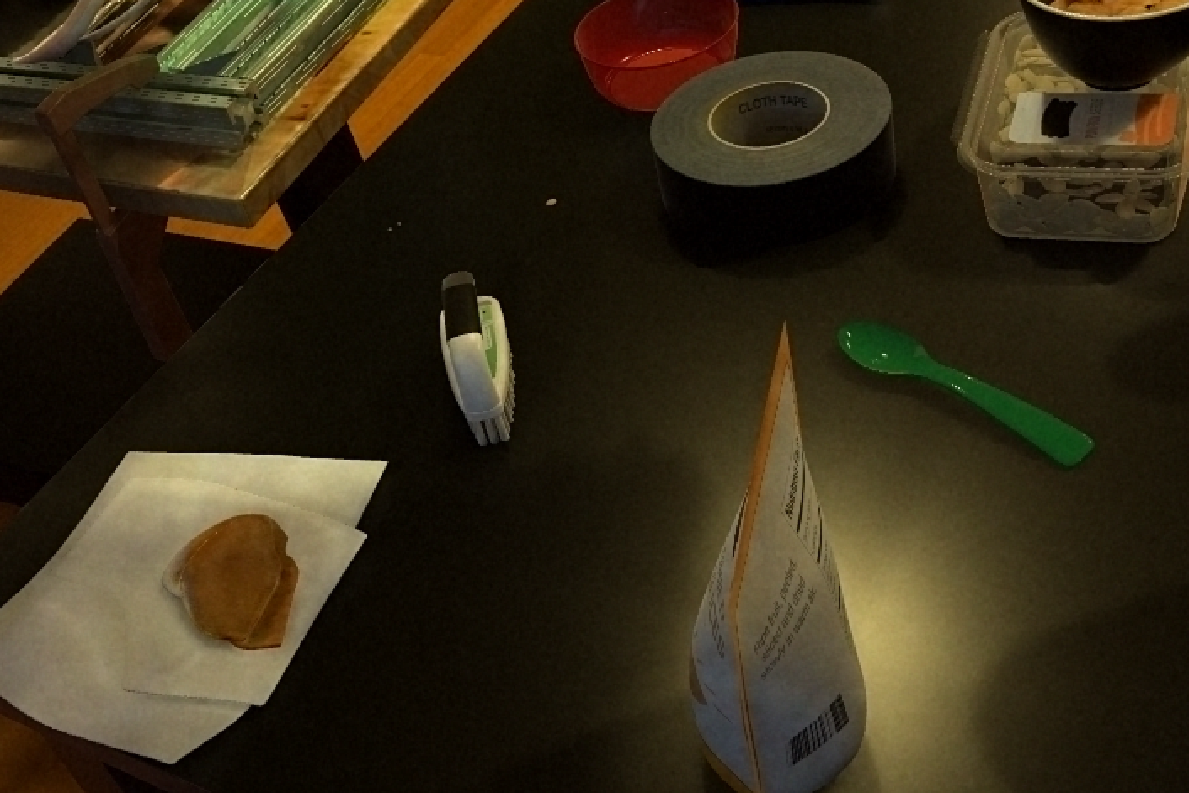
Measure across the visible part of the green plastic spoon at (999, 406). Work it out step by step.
Actual size ≈ 15.6 cm
Edge pixels: (840, 328), (1090, 452)
Size in the image = √((1090 - 840)² + (452 - 328)²) = 279 px
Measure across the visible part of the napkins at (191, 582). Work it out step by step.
Actual size ≈ 20.2 cm
Edge pixels: (60, 731), (301, 458)
Size in the image = √((301 - 60)² + (731 - 458)²) = 364 px
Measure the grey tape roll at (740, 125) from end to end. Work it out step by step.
Actual size ≈ 14.8 cm
Edge pixels: (657, 173), (892, 126)
Size in the image = √((892 - 657)² + (173 - 126)²) = 240 px
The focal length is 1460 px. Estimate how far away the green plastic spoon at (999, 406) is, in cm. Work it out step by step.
Distance = focal length · actual size / size in the image = 1460 · 15.6 / 279 = 81.6 cm
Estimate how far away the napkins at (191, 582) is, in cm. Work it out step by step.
Distance = focal length · actual size / size in the image = 1460 · 20.2 / 364 = 81.0 cm
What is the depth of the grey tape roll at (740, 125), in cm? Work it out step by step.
Distance = focal length · actual size / size in the image = 1460 · 14.8 / 240 = 90.0 cm
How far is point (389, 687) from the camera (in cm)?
72.8
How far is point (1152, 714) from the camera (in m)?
0.626
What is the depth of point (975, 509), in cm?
73.0
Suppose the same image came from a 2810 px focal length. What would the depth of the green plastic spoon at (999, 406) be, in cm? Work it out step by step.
Distance = focal length · actual size / size in the image = 2810 · 15.6 / 279 = 157.1 cm
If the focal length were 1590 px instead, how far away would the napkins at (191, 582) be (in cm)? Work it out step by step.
Distance = focal length · actual size / size in the image = 1590 · 20.2 / 364 = 88.2 cm
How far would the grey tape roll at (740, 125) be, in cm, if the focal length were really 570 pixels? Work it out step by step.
Distance = focal length · actual size / size in the image = 570 · 14.8 / 240 = 35.1 cm
